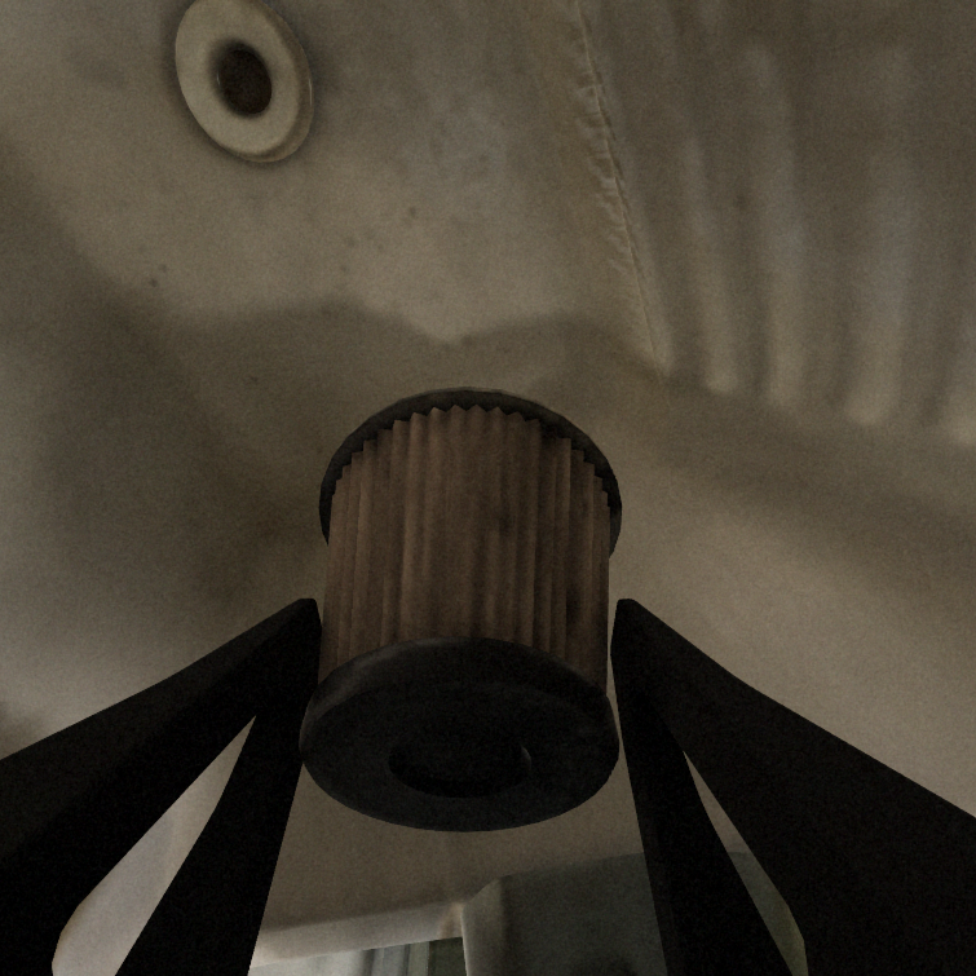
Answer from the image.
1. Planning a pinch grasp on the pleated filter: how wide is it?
2.0 in
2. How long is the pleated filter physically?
3.2 in
